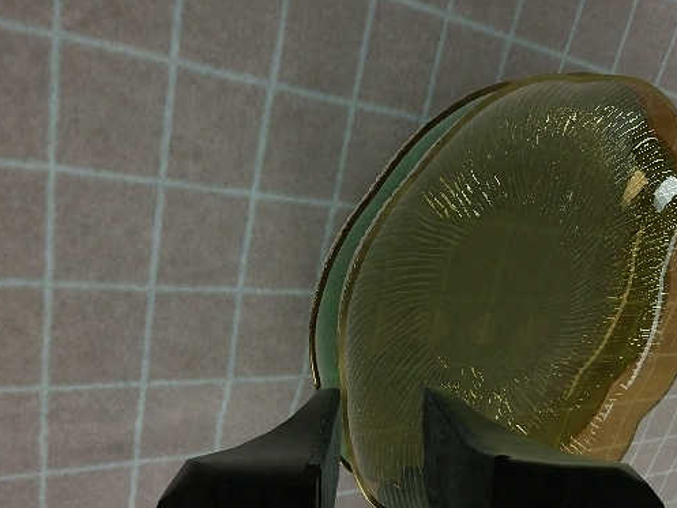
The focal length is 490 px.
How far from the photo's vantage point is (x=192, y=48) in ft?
0.630

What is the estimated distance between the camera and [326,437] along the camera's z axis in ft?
0.310

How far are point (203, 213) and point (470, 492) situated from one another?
167 mm

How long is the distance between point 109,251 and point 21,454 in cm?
10.4

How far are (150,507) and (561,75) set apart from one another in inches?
11.43

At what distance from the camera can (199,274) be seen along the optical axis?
226 mm

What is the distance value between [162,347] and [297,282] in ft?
0.230

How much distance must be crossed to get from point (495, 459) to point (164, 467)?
0.230 meters

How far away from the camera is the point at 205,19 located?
19.0cm

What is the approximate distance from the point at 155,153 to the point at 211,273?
0.059 m

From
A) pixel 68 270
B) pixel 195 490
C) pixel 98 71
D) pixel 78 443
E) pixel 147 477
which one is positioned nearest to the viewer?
pixel 195 490

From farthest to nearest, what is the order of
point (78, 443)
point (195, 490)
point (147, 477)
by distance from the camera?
point (147, 477), point (78, 443), point (195, 490)

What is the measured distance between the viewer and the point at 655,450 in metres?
0.462

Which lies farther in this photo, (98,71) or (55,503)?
(55,503)

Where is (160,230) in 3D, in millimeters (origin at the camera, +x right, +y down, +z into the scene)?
(-76, -10, 212)

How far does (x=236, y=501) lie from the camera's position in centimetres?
6.7

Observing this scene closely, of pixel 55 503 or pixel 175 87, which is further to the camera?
pixel 55 503

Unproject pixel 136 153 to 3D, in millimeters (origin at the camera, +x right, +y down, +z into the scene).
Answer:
(-80, -40, 198)

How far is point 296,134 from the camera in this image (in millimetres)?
219

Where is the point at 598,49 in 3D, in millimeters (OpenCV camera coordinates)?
(146, -114, 270)

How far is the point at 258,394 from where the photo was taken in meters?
0.257

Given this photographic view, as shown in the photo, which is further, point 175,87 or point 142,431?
point 142,431

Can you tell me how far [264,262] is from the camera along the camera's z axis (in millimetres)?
236
